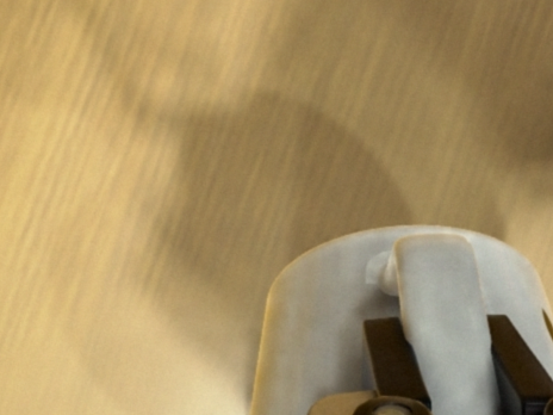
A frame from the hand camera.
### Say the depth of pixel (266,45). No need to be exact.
Approximately 30 cm.

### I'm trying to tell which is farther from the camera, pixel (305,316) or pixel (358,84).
Pixel (358,84).

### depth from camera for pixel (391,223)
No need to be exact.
Approximately 30 cm.

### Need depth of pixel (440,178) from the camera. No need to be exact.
Approximately 30 cm.

